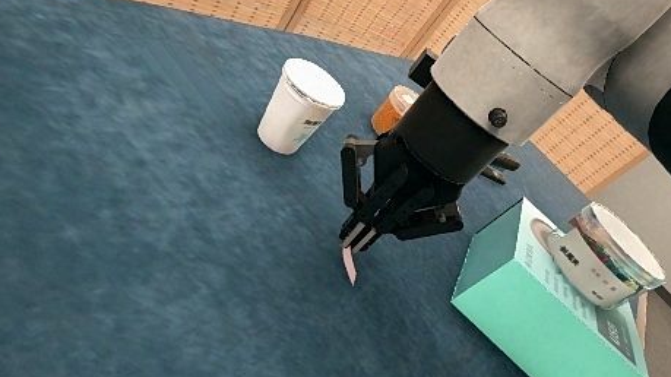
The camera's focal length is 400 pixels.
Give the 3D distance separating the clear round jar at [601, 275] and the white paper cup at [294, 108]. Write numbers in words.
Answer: Three hundred fifty-nine millimetres.
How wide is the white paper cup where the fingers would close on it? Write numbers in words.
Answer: Fifty-nine millimetres.
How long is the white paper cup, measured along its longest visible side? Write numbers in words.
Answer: One hundred six millimetres.
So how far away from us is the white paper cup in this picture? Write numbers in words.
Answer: Four hundred six millimetres.
